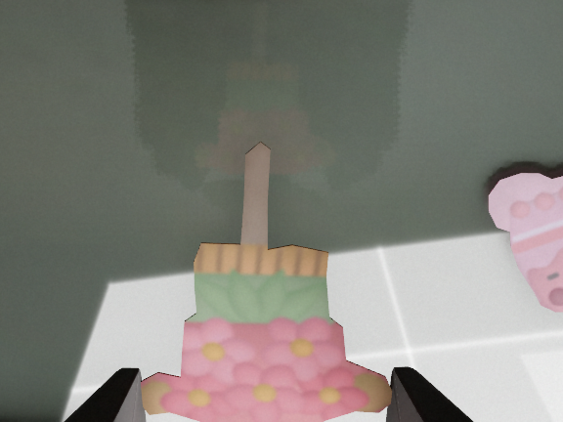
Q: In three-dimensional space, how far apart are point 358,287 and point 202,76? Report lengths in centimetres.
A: 5.5 cm
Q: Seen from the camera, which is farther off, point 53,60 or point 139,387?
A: Point 53,60
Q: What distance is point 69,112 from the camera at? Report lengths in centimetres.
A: 12.4 cm
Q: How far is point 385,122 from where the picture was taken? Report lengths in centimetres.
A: 12.6 cm
